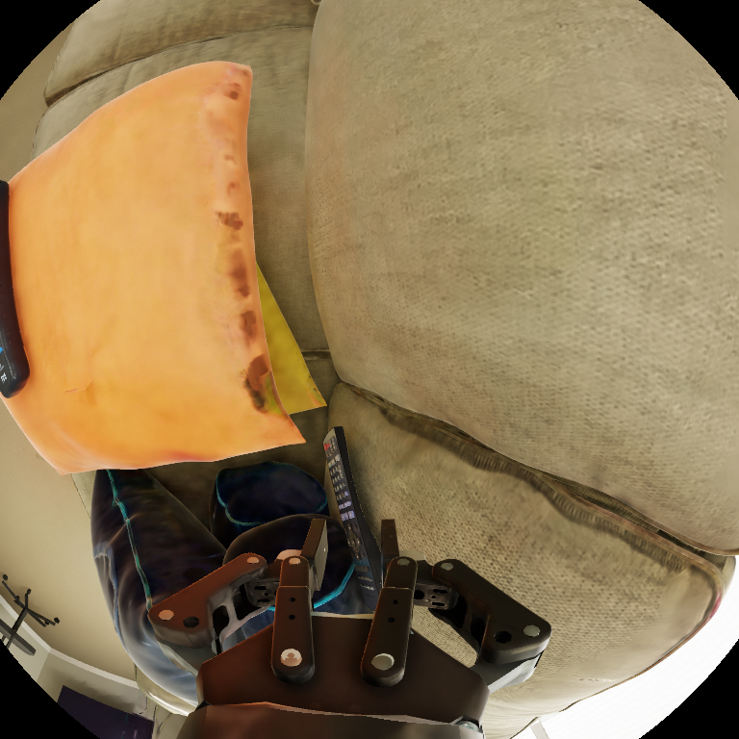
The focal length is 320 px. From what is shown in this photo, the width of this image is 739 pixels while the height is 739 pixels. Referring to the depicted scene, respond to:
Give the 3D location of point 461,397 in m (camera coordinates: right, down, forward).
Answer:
(0.060, 0.019, 0.200)

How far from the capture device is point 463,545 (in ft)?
0.64

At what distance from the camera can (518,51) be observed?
7.9cm

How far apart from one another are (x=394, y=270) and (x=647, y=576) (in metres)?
0.25

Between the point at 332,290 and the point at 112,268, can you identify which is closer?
the point at 112,268

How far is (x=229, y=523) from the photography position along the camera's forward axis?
13.09 inches

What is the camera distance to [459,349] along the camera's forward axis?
173mm

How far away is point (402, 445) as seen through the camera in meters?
0.29

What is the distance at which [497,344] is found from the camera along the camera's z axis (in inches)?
5.91

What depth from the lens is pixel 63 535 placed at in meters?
0.90

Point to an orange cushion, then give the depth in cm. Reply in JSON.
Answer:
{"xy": [178, 247], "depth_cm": 16.8}

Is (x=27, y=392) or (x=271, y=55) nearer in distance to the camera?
(x=27, y=392)

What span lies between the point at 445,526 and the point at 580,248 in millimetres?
202

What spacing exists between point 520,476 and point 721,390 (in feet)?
0.48

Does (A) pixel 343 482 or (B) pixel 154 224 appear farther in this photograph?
(A) pixel 343 482

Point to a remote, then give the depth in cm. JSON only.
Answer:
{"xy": [352, 519], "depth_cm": 27.5}

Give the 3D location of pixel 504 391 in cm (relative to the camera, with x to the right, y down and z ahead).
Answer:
(7.4, 1.2, 16.2)

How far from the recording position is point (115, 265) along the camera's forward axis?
0.15 metres

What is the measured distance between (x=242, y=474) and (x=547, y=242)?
41.7 centimetres
